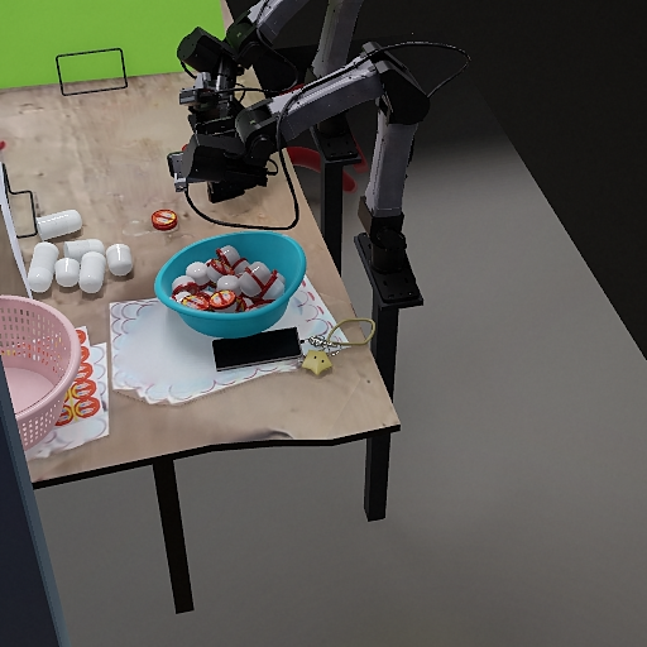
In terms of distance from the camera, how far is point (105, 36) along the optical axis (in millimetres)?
2541

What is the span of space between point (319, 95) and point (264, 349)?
451 mm

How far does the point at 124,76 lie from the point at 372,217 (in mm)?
922

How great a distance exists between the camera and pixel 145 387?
1.891 m

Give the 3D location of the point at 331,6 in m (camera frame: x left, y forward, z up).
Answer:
(-0.016, 2.231, 0.632)

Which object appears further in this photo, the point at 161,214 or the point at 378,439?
the point at 378,439

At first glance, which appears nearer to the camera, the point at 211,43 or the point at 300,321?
the point at 300,321

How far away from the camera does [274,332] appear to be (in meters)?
1.978

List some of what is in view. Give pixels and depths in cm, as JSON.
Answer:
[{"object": "black phone", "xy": [244, 356], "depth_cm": 193.4}, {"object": "pink plastic basket", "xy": [32, 378], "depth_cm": 190.2}, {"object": "white printed paper sheet", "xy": [158, 370], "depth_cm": 191.9}, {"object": "teal blue container", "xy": [271, 243], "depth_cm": 206.6}, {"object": "yellow star keychain", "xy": [317, 365], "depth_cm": 191.3}]

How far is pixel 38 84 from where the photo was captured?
8.501ft

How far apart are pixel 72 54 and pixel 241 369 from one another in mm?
1020

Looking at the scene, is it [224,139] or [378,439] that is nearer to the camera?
[224,139]

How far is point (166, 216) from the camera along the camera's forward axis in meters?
2.215

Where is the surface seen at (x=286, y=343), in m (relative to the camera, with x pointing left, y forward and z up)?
(0.065, 1.959, -0.034)

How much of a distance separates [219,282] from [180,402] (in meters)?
0.246

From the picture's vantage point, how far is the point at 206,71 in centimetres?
217.3

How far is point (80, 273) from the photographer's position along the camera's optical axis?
6.743 feet

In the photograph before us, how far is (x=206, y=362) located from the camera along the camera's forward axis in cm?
193.5
